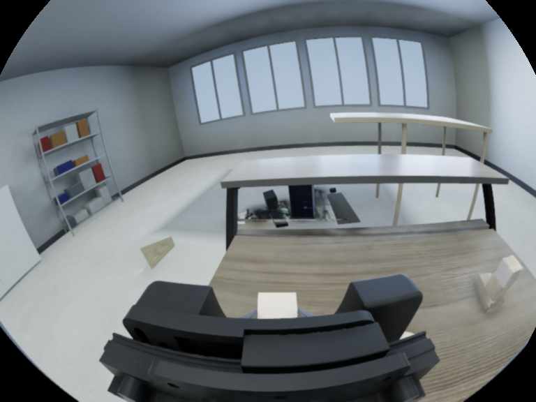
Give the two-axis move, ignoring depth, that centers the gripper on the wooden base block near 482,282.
Right by 314 millimeters, down by 38 millimeters.
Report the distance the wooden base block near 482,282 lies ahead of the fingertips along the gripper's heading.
About 13 millimeters.
